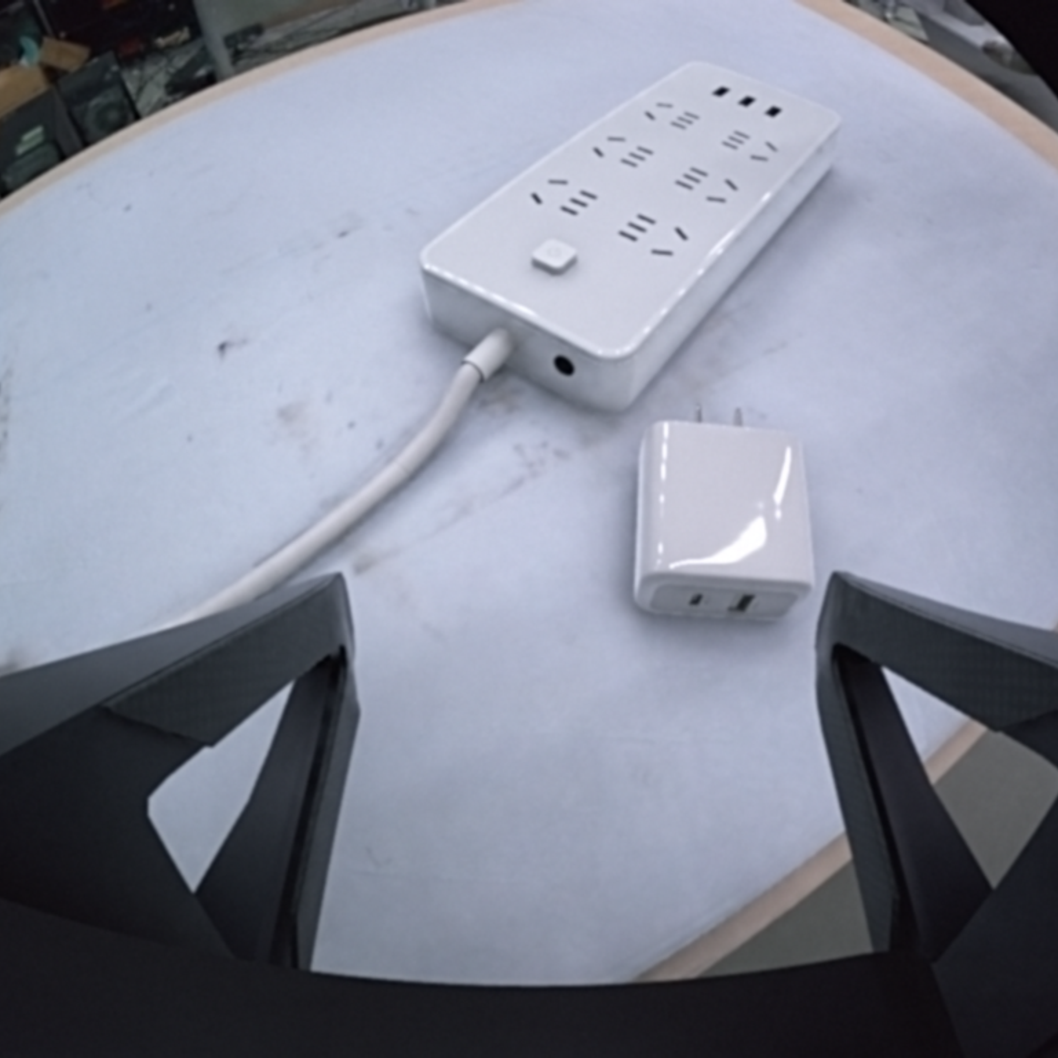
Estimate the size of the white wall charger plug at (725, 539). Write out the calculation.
Real span ≈ 5.4 cm
Edge pixels: (723, 616), (730, 425)
Apparent span = √((730 − 723)² + (616 − 425)²) = 191 px
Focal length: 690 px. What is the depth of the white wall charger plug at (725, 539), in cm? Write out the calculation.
Distance = focal length × real span / apparent span = 690 × 5.4 / 191 = 19.5 cm
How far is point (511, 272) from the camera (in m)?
0.218
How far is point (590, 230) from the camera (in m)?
0.227
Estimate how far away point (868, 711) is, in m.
0.090
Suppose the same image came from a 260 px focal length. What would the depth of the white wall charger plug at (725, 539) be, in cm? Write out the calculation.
Distance = focal length × real span / apparent span = 260 × 5.4 / 191 = 7.4 cm
